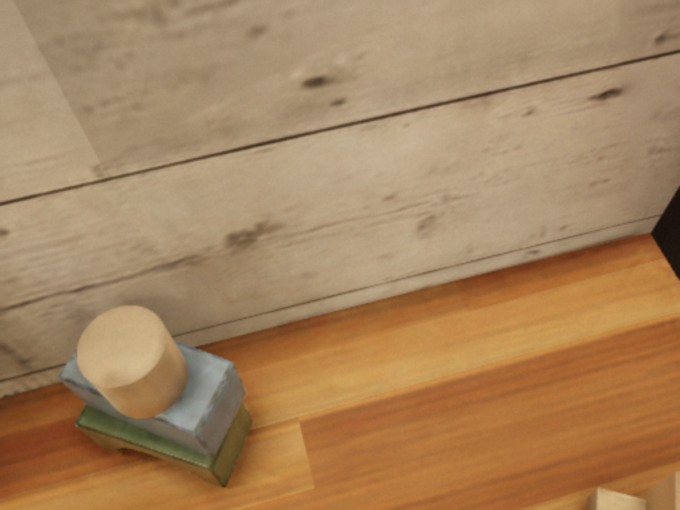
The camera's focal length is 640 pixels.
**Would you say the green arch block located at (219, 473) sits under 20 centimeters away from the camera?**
no

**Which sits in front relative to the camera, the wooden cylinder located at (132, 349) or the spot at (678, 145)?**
wooden cylinder located at (132, 349)

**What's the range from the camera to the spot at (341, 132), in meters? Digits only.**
0.210

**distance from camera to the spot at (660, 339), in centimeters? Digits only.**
29.1

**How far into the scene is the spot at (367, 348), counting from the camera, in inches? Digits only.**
11.6

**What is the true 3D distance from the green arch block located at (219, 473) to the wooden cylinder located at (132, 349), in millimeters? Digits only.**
75

